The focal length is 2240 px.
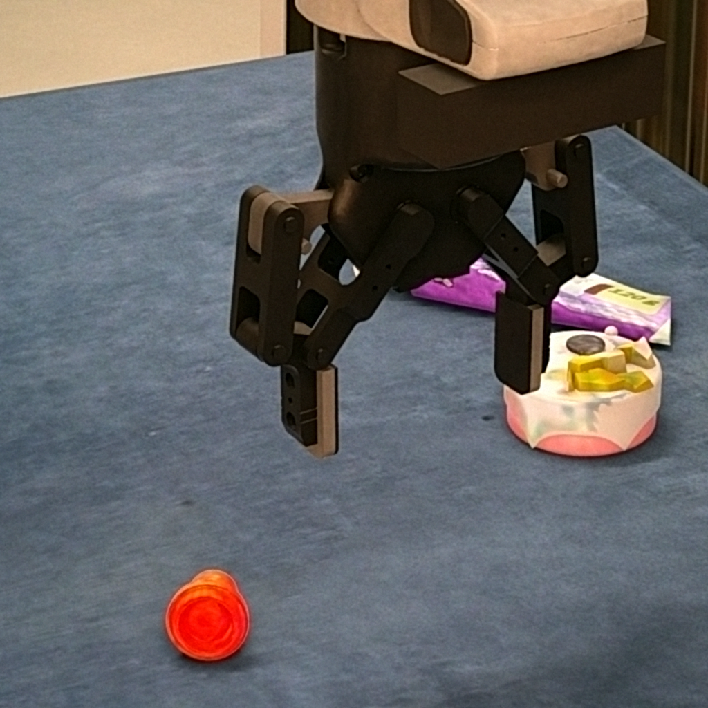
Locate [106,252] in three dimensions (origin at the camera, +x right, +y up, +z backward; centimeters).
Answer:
(-13.3, 5.5, -120.5)

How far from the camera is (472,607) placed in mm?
891

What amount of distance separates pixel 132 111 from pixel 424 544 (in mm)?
544

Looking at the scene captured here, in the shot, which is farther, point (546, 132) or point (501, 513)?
point (501, 513)

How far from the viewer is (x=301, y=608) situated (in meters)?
0.89

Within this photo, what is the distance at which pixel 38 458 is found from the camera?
3.289ft

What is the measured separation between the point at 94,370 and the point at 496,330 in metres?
0.28

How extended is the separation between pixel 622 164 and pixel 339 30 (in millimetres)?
585

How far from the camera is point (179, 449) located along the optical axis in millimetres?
1009

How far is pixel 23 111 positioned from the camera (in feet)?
4.59

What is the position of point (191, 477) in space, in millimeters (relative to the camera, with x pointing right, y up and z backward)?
(-71, -54, -986)

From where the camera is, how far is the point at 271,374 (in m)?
1.07

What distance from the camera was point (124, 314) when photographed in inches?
44.70

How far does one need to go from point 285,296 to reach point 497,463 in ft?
0.80

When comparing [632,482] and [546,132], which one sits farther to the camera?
[632,482]

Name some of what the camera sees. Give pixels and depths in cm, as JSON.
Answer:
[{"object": "small stopper shaped toy", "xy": [207, 618], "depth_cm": 85.8}]

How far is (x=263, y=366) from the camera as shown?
1.08 meters

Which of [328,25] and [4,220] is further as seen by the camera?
[4,220]
